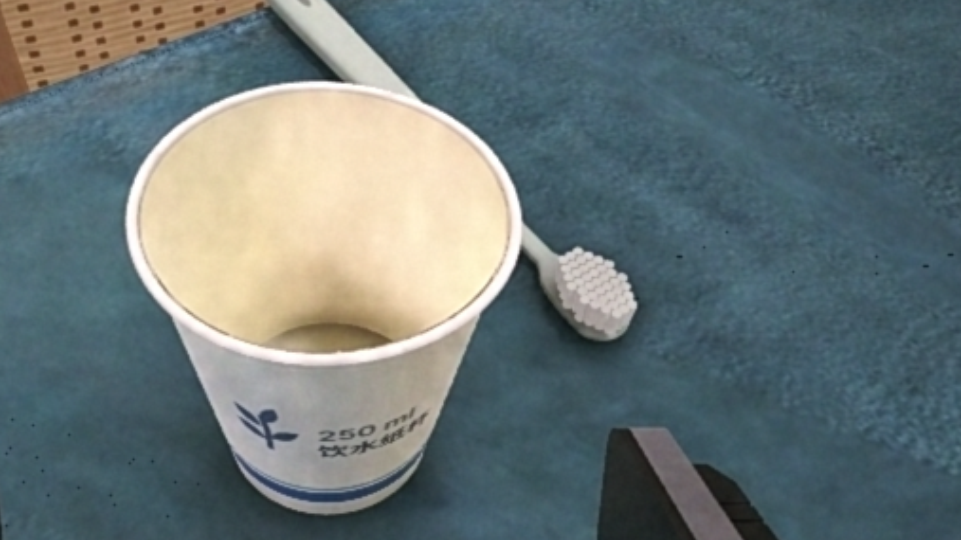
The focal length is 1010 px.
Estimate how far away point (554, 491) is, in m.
0.258
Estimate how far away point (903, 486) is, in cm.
25.9
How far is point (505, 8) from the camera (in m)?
0.360
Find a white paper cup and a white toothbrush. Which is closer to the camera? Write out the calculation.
White paper cup: pixel (397, 232), depth ~ 24.1 cm
White toothbrush: pixel (601, 300), depth ~ 27.3 cm
Comparison: 24.1 < 27.3
Closer: white paper cup
